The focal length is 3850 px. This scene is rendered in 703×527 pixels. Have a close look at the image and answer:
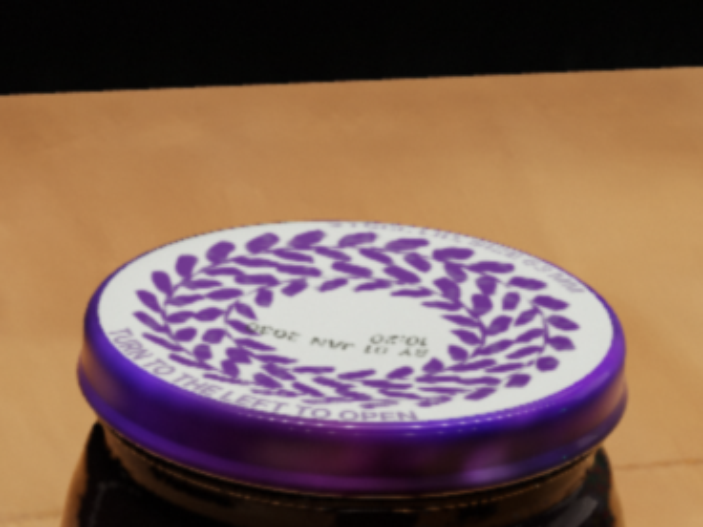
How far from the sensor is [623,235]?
2.808 ft

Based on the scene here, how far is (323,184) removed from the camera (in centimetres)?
87.6

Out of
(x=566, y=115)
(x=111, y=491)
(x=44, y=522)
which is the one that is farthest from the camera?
(x=566, y=115)

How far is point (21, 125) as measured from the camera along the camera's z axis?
902 millimetres

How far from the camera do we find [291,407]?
1.444 feet

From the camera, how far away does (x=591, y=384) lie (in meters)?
0.451

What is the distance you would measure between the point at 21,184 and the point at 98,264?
0.050 meters

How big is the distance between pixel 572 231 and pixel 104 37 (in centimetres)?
15.5

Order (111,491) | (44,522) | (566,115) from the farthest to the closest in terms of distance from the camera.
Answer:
(566,115), (44,522), (111,491)

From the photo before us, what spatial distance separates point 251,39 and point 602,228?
139 millimetres

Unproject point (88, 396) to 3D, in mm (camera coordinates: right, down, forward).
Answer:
(-31, 16, 458)

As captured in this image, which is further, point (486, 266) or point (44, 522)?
point (44, 522)

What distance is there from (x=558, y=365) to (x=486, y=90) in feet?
1.606

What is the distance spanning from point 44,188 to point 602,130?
0.461 feet

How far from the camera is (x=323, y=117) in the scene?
918 mm

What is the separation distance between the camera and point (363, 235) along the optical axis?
1.608ft

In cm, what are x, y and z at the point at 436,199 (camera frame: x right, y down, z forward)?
(1.9, -1.4, 87.1)

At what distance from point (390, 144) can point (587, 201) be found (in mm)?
54

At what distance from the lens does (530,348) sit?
1.515ft

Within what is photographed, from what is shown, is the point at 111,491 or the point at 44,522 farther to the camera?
the point at 44,522

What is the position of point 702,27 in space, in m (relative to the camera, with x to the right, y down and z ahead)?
(0.093, -0.063, 1.023)

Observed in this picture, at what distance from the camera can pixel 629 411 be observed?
0.767m
